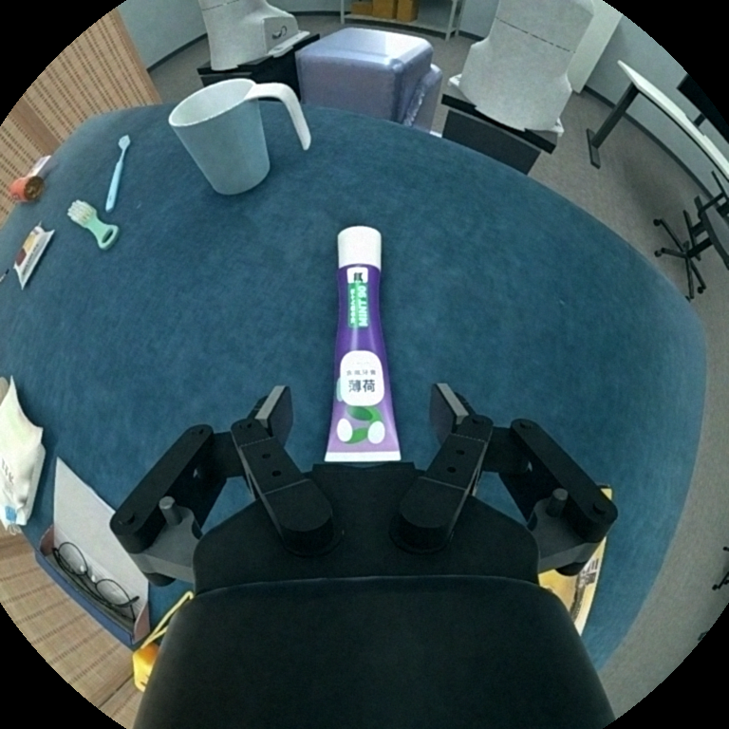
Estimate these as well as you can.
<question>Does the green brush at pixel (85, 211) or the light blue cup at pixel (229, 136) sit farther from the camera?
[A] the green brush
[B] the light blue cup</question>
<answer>[A]</answer>
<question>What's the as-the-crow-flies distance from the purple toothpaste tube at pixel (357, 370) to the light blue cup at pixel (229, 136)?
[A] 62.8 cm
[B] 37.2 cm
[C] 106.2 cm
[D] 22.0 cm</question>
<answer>[D]</answer>
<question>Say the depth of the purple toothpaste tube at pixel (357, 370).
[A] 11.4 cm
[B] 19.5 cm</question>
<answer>[B]</answer>
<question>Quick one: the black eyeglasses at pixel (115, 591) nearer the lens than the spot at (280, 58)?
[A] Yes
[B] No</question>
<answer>[A]</answer>
